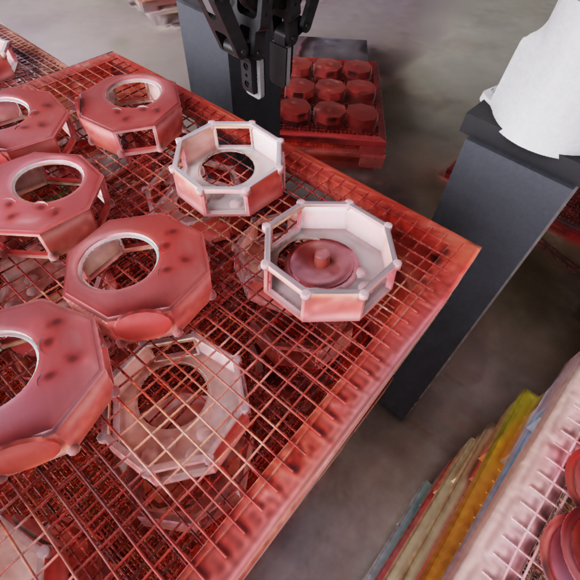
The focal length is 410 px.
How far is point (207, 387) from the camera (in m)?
0.38
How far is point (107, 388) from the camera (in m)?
0.30
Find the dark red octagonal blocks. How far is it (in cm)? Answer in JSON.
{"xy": [359, 94], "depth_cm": 162.5}
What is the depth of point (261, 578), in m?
0.90
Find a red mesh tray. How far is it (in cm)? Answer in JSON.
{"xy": [448, 252], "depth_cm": 41.5}
